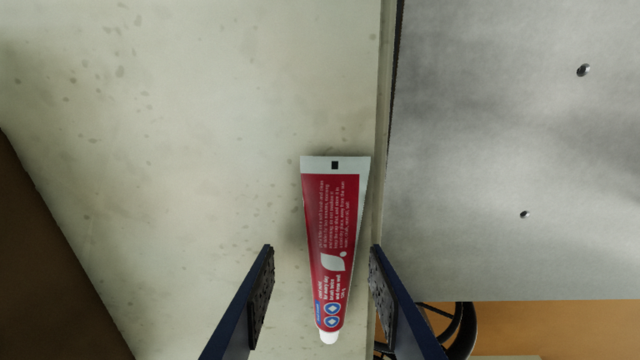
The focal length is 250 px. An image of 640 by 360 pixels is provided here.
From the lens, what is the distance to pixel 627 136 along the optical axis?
28.6 centimetres

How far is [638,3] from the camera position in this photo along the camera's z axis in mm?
231

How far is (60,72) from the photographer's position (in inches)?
4.81

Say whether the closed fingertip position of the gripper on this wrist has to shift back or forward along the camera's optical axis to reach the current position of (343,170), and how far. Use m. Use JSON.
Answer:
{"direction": "back", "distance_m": 0.019}

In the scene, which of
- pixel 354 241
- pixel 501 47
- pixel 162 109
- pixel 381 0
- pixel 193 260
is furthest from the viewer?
pixel 501 47

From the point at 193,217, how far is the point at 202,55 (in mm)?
96

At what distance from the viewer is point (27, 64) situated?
12.1 cm

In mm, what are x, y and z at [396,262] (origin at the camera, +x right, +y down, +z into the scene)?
(114, 124, 369)

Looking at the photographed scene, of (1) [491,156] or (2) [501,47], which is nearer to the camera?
(2) [501,47]

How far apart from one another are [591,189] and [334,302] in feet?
1.232

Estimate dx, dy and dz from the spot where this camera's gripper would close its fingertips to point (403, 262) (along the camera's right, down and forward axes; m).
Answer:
(0.124, 0.071, 0.213)

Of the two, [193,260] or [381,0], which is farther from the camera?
[193,260]

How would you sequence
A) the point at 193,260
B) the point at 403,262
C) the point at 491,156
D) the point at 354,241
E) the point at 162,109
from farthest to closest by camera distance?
the point at 403,262 > the point at 491,156 > the point at 193,260 > the point at 354,241 > the point at 162,109

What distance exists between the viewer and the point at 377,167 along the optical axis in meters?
0.148

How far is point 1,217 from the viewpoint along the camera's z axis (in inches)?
5.23

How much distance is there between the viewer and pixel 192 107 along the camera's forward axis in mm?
129

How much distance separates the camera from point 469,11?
9.18 inches

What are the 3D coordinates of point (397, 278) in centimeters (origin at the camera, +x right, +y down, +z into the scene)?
(3.7, 4.7, 11.9)

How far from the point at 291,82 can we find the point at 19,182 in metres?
0.166

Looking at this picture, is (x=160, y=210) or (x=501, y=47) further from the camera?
(x=501, y=47)

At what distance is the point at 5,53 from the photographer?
0.389ft

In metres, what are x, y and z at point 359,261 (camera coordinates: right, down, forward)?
(0.028, 0.058, 0.176)

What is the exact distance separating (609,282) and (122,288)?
63.9 centimetres

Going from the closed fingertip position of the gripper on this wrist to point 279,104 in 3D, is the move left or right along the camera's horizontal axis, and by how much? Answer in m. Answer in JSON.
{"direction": "left", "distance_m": 0.022}

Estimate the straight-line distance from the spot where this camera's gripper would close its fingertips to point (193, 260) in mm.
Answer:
92

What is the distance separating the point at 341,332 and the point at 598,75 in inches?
14.35

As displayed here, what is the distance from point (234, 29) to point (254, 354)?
0.831 ft
